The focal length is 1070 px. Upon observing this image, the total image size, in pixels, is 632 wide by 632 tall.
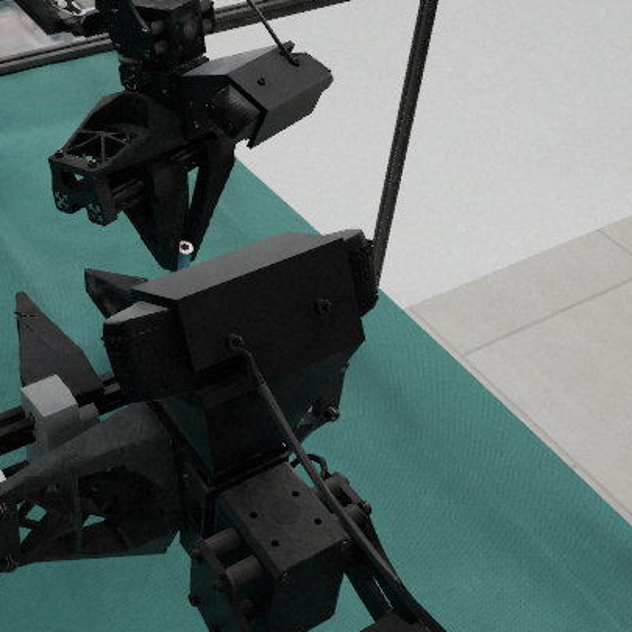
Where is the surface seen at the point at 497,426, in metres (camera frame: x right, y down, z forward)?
(0.128, 0.079, 0.786)

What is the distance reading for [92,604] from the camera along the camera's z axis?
639 millimetres

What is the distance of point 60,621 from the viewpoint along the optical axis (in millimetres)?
627

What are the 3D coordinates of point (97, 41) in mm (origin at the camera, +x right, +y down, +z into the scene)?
(-229, -289, 1104)

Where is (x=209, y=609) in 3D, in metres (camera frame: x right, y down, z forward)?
(-0.034, 0.092, 0.341)

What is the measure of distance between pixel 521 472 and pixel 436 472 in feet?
0.197

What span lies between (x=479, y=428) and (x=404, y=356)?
8.3 cm

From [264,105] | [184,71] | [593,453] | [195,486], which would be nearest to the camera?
[195,486]

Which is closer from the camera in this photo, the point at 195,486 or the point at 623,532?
the point at 195,486

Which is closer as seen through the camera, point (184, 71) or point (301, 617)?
point (301, 617)

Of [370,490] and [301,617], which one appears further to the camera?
[370,490]

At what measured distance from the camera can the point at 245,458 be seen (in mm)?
344

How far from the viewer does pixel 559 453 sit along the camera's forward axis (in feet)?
5.840

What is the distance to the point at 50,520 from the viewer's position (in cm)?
37.2

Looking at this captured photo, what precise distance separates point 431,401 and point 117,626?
287mm

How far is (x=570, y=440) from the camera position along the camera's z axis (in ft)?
5.917

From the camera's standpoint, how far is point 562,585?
0.695 meters

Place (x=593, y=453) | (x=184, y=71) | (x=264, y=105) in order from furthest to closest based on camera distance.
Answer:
(x=593, y=453)
(x=184, y=71)
(x=264, y=105)

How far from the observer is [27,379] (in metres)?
0.372

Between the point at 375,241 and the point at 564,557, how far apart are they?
1249 mm

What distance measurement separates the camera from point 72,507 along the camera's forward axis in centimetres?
36.4

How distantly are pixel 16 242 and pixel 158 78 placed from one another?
0.978ft

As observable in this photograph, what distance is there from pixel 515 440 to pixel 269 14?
63.7cm
